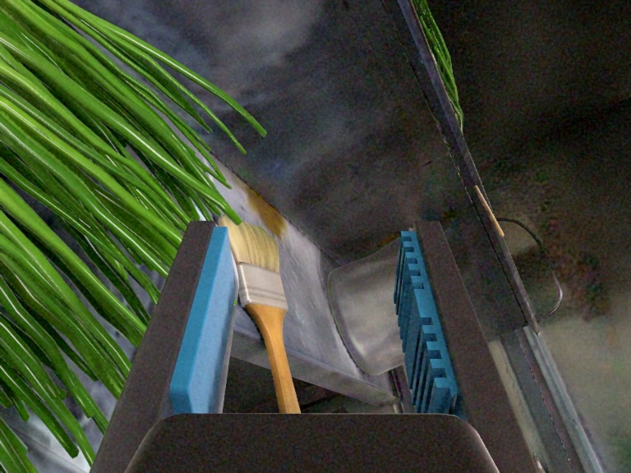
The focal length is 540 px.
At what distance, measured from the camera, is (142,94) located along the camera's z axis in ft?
0.819

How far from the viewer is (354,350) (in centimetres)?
53.2

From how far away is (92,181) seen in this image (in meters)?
0.185

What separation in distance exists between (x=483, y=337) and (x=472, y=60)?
110.3cm

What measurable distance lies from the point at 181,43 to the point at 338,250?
317mm

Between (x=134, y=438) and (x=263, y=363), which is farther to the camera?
(x=263, y=363)

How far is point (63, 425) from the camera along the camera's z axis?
0.661 feet

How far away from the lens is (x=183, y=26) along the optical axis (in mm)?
330

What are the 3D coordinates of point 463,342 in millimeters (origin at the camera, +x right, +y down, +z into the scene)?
(25, 18, 91)

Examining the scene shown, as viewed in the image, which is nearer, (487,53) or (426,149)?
(426,149)

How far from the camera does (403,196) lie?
54.1cm

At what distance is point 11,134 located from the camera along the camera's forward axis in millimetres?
164

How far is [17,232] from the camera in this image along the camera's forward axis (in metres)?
0.147

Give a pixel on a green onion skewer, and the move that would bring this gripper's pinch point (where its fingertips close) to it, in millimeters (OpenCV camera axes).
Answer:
[151,219], offset (-56, -12, 56)

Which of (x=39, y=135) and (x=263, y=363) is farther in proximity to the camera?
(x=263, y=363)

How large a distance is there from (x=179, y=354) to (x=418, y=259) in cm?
5.2

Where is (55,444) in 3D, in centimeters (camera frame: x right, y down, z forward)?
(-9.5, 7.6, 19.6)

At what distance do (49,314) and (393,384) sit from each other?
529mm
